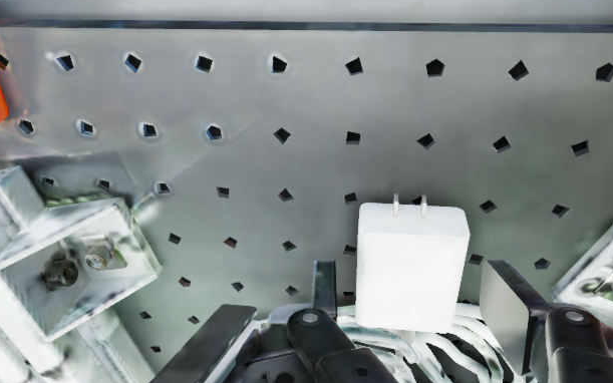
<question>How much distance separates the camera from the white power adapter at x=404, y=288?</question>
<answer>6.7 in.</answer>
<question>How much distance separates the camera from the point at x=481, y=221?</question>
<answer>6.9 in.</answer>
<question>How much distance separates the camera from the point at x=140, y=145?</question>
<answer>7.1 in.</answer>
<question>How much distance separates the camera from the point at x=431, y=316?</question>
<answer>7.0 in.</answer>
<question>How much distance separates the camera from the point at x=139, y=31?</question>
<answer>6.1 in.</answer>
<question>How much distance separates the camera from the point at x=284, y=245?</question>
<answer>7.8 in.</answer>
